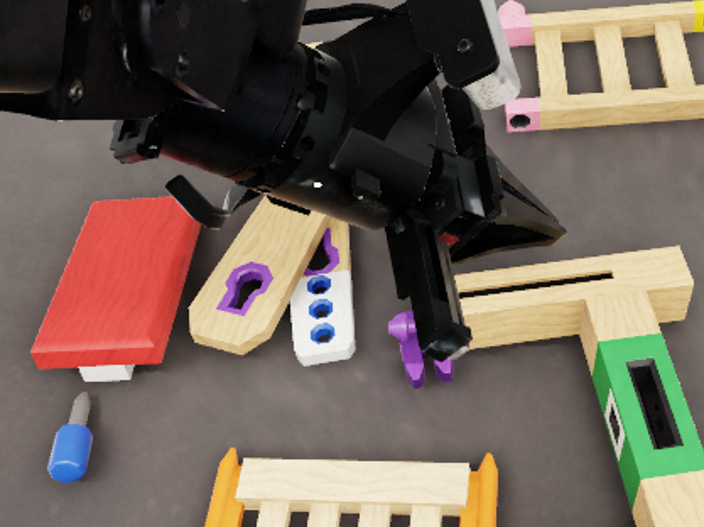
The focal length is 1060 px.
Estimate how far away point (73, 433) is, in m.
0.508
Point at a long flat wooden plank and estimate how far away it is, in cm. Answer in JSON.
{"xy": [306, 331], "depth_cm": 54.4}
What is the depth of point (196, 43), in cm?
30.8
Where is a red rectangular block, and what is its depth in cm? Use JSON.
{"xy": [139, 255], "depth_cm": 57.2}
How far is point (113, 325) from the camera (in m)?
0.533
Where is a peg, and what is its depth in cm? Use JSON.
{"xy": [75, 451], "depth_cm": 50.1}
